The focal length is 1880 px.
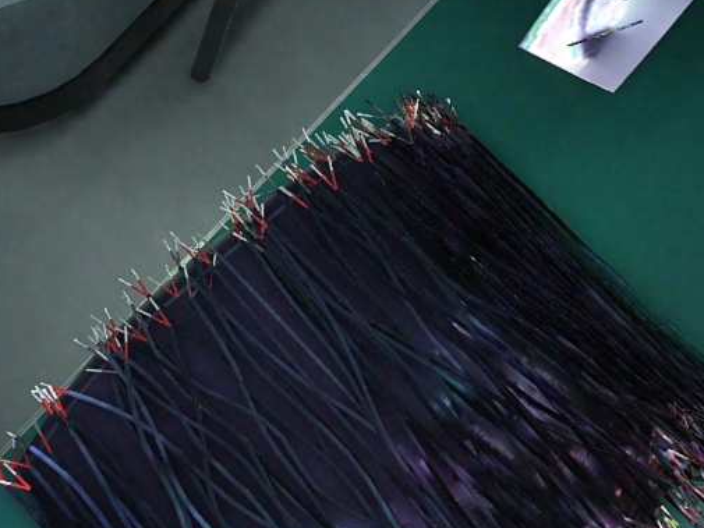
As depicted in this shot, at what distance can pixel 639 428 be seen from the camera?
2.984 feet

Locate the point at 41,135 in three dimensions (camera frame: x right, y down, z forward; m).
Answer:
(-0.306, -0.126, 1.849)

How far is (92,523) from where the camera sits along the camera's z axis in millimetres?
935

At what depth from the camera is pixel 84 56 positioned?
173.8 cm

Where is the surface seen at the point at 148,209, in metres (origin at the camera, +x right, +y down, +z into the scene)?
(-0.198, -0.053, 1.824)

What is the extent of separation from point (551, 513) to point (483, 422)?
0.06 metres

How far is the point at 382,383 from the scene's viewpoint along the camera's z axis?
920mm

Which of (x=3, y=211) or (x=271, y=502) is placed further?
(x=3, y=211)

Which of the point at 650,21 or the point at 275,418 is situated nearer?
the point at 275,418

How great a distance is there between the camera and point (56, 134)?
1.85 meters

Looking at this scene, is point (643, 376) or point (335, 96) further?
point (335, 96)

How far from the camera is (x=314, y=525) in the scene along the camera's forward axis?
0.91 metres

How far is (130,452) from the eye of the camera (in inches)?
36.95

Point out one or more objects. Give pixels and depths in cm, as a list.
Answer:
- white paper sheet [609,63]: 105.9 cm

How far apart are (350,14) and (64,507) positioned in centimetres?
105.4

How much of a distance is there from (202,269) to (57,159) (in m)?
0.92

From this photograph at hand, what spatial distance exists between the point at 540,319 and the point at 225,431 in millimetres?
166

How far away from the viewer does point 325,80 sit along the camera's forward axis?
6.185 ft
